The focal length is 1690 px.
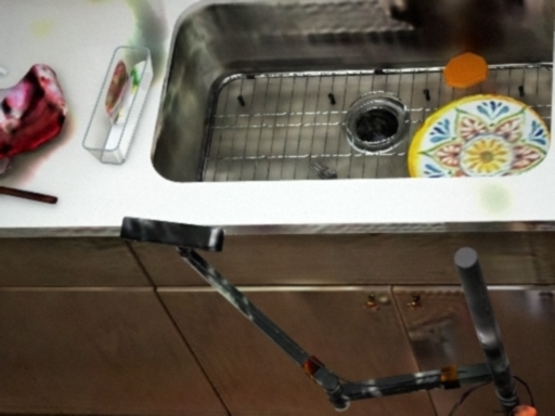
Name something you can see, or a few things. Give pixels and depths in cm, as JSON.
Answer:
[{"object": "orange disc", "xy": [470, 63], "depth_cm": 327.5}, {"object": "sink rack", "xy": [332, 98], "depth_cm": 333.8}]

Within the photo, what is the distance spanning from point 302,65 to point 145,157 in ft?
1.553

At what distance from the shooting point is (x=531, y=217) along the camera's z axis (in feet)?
9.305

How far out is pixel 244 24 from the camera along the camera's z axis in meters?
3.313

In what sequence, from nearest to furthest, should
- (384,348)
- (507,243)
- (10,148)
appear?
(507,243) → (10,148) → (384,348)

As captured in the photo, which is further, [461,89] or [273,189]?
[461,89]

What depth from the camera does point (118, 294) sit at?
3.268m

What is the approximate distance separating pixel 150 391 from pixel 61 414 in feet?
1.096

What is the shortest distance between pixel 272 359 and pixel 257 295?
28.0cm

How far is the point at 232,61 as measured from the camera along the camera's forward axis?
134.58 inches

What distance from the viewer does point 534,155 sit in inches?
123.76

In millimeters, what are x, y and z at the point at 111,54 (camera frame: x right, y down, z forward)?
(-319, -294, 3233)

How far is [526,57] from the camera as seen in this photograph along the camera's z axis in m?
3.290

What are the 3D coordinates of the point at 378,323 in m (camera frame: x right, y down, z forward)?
(0.195, 0.222, 3.243)

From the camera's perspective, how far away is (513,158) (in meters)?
3.155

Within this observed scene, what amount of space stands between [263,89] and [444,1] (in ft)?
1.457

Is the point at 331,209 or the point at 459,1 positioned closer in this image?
the point at 331,209

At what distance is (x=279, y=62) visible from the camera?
3.404m
